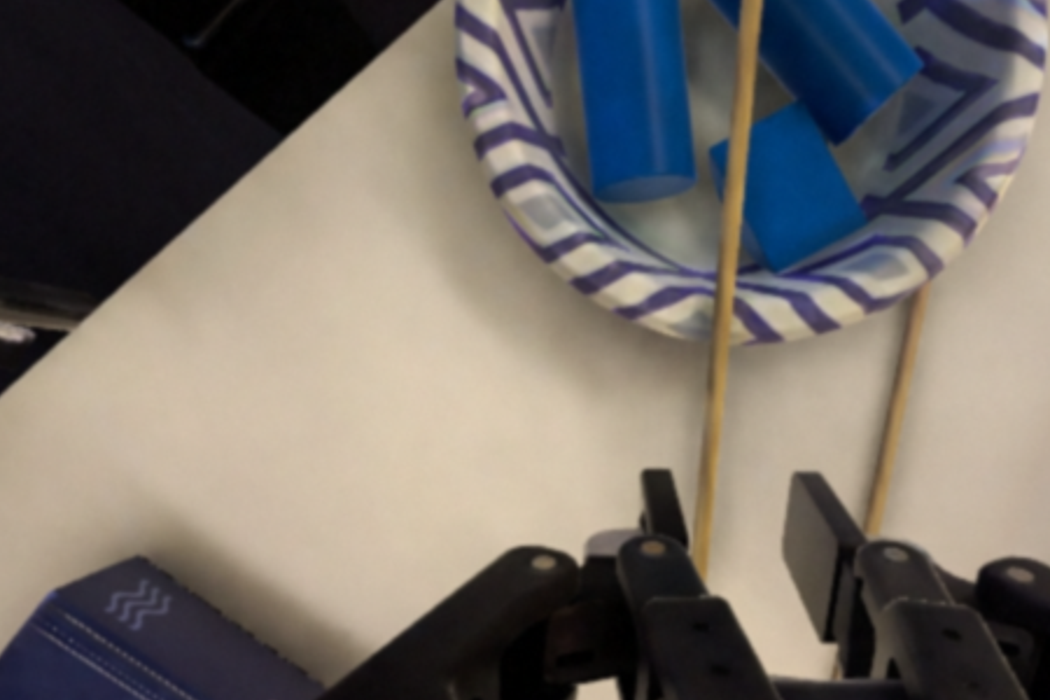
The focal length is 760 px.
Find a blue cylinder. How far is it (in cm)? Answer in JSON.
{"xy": [635, 87], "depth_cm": 19.6}
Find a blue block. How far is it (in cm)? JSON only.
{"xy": [801, 187], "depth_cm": 21.0}
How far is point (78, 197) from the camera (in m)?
0.955
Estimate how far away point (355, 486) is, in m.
0.239
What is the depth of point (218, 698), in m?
0.206
